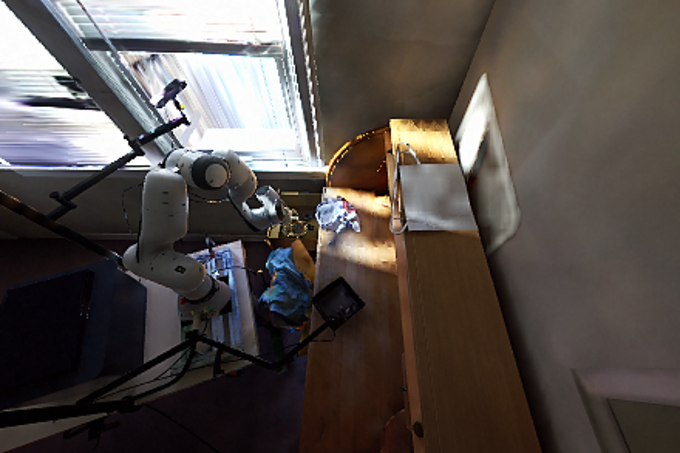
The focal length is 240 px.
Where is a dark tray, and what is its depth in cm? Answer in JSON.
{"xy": [343, 297], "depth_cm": 107.0}
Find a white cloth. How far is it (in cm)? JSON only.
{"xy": [331, 220], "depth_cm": 120.1}
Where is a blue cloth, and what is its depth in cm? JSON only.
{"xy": [294, 296], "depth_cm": 109.1}
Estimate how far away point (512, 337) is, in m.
0.65
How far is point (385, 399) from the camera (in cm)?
88.4
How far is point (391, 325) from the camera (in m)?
1.01
